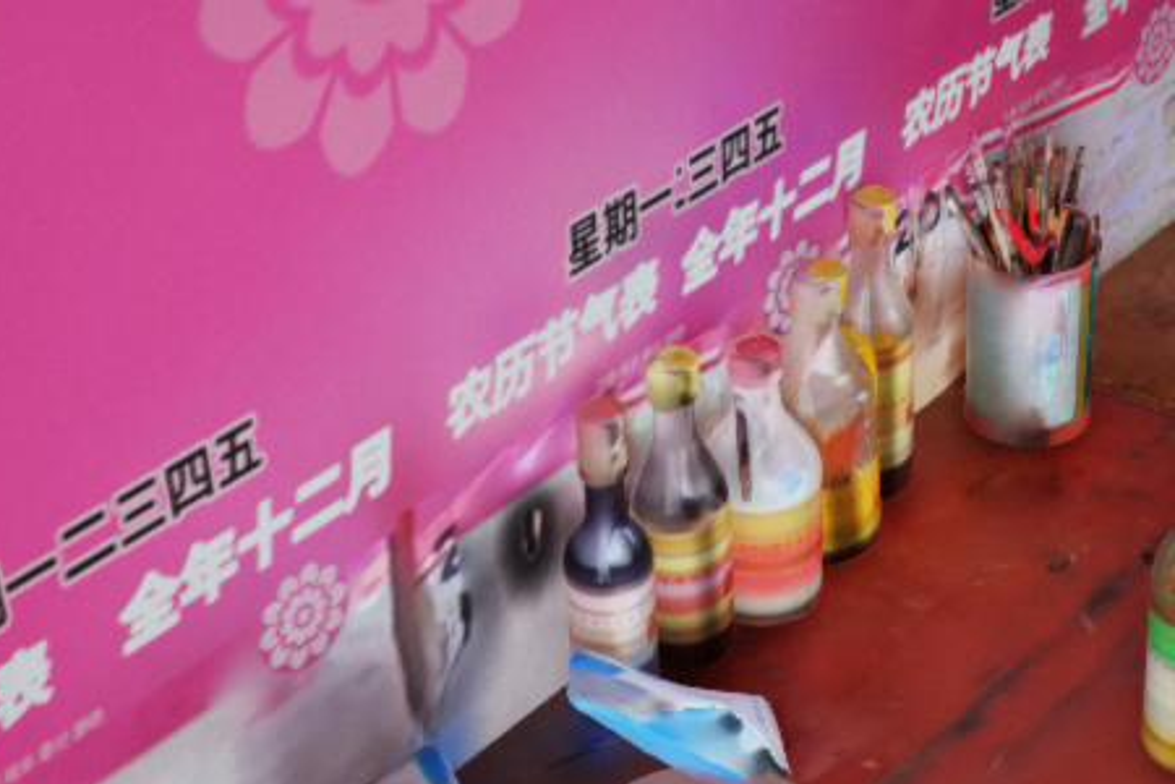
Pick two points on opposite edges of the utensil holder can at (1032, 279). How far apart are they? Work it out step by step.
True size ≈ 24.5 cm
Endpoints: (1032, 144), (1032, 446)
Size in the image = 446 - 144 = 302 px
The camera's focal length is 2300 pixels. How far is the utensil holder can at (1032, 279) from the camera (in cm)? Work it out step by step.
Depth = focal length * true size / size in the image = 2300 * 24.5 / 302 = 186.6 cm
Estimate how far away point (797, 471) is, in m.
1.596
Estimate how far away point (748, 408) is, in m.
1.587
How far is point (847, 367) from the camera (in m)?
1.644
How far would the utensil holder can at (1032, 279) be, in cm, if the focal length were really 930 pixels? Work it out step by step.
Depth = focal length * true size / size in the image = 930 * 24.5 / 302 = 75.4 cm
